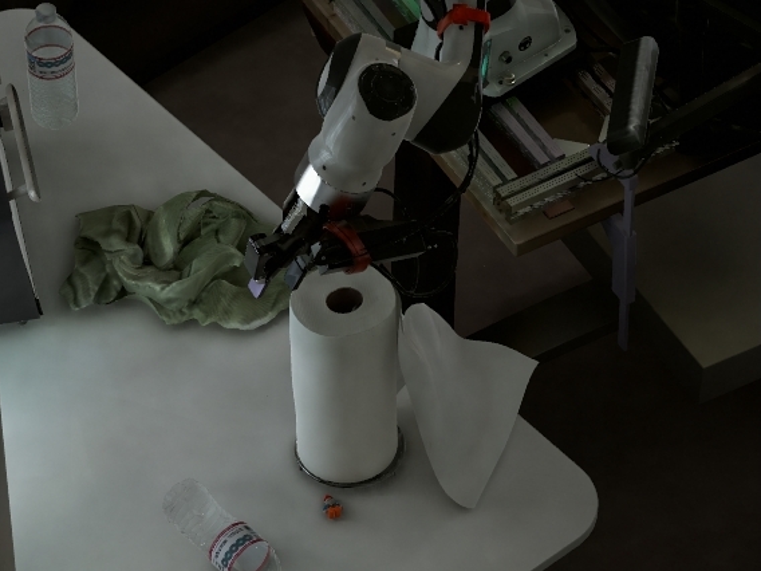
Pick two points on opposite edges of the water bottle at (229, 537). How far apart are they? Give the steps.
True size ≈ 6.1 cm
Edges: (209, 560), (243, 522)
Apparent size = √((243 − 209)² + (560 − 522)²) = 51 px
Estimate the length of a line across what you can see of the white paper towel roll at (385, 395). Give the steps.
True size ≈ 24.2 cm
Edges: (342, 482), (429, 307)
Apparent size = √((429 − 342)² + (482 − 307)²) = 195 px
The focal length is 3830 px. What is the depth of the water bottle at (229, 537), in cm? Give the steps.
Depth = focal length × true size / apparent size = 3830 × 6.1 / 51 = 458.1 cm
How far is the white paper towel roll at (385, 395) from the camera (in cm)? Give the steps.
Depth = focal length × true size / apparent size = 3830 × 24.2 / 195 = 475.3 cm
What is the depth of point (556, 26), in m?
5.088
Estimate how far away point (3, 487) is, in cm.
392.4
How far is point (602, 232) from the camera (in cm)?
564.5
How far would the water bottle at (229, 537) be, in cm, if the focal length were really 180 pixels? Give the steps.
Depth = focal length × true size / apparent size = 180 × 6.1 / 51 = 21.5 cm
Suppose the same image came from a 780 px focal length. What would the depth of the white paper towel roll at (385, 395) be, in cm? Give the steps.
Depth = focal length × true size / apparent size = 780 × 24.2 / 195 = 96.8 cm
